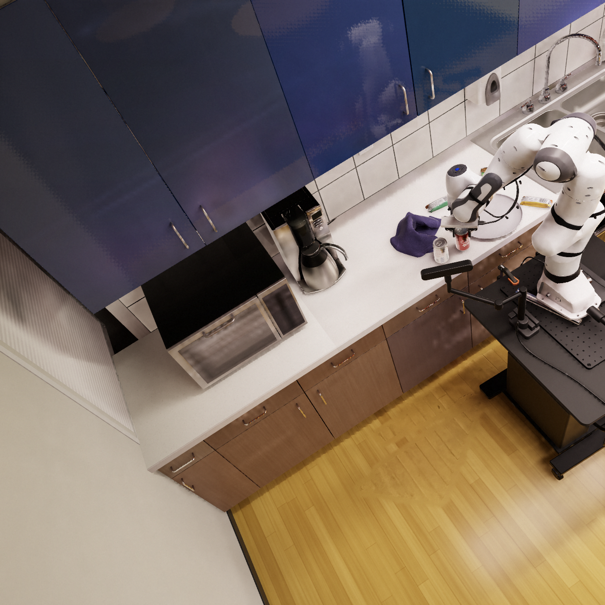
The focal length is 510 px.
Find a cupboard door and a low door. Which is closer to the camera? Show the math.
Cupboard door: at (349, 45), depth ~ 149.9 cm
Low door: at (285, 426), depth ~ 227.3 cm
Depths: 149.9 < 227.3
Closer to the camera: cupboard door
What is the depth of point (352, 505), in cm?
248.1
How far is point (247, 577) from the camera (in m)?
2.29
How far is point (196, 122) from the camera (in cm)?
143.1
